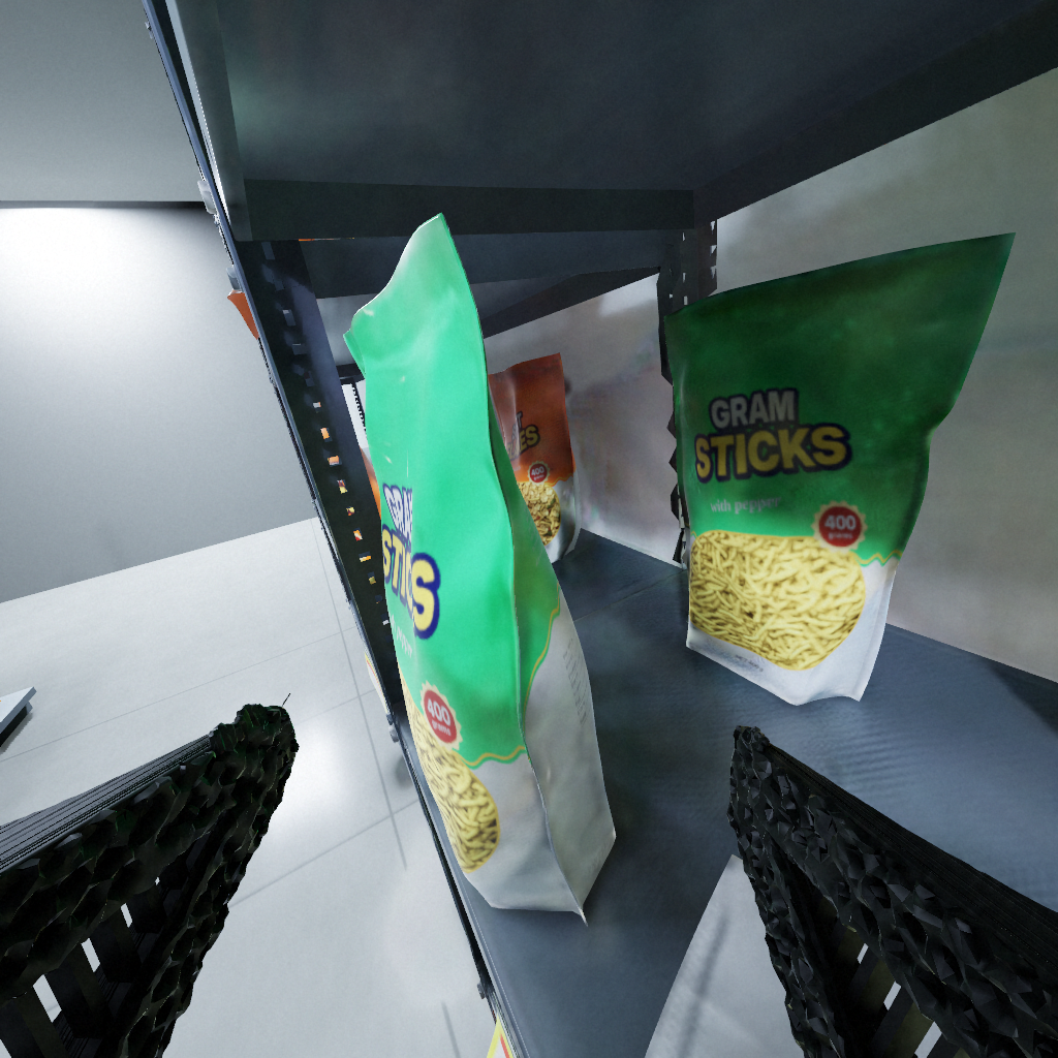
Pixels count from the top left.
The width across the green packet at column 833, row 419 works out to 16.3 cm.
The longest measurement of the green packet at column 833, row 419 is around 27.8 cm.
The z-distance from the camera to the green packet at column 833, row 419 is 24.8 cm.
